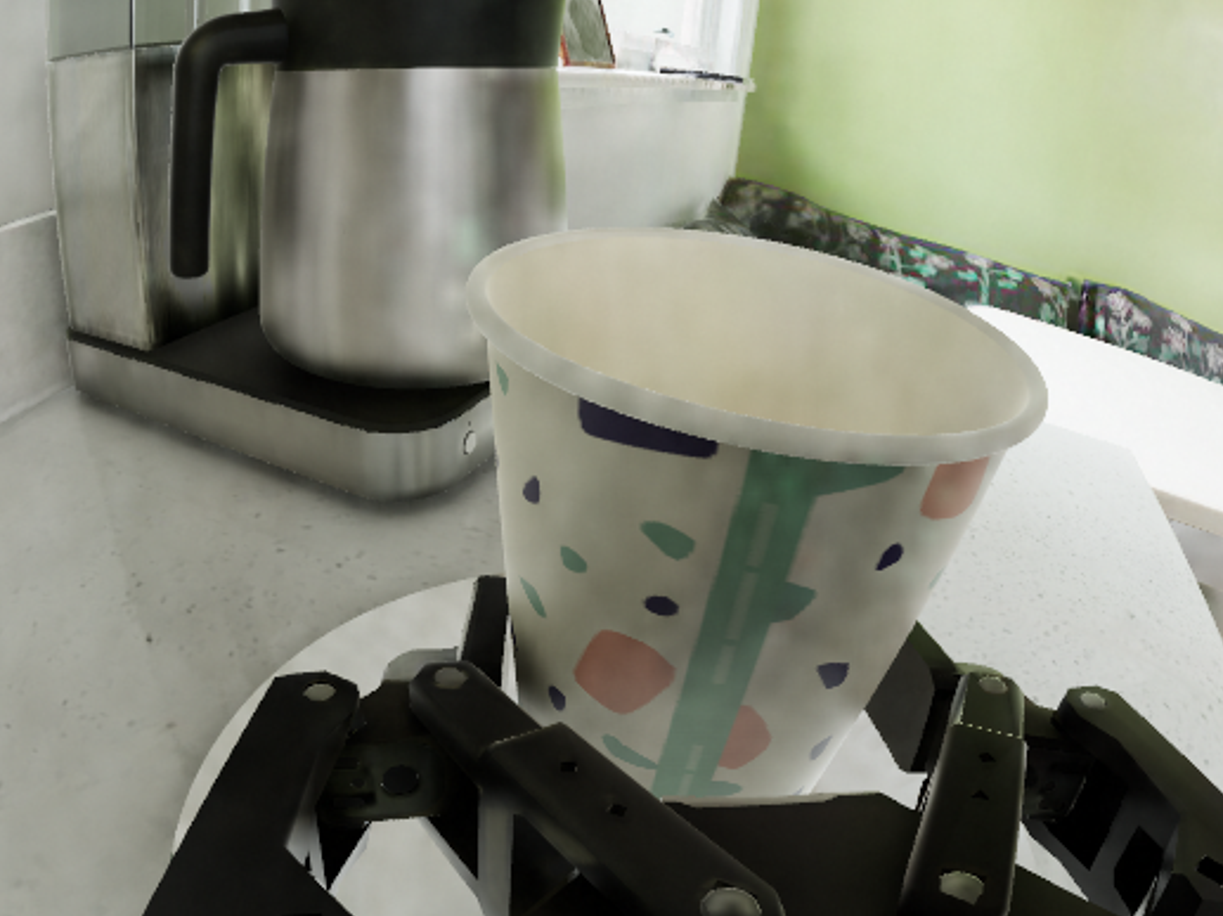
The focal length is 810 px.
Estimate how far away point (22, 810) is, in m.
0.18
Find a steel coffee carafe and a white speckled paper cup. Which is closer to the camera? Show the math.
Steel coffee carafe: pixel (360, 119), depth ≈ 27.9 cm
White speckled paper cup: pixel (668, 455), depth ≈ 8.8 cm
Depths: 8.8 < 27.9
Closer: white speckled paper cup
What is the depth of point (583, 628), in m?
0.11
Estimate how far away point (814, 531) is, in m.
0.09
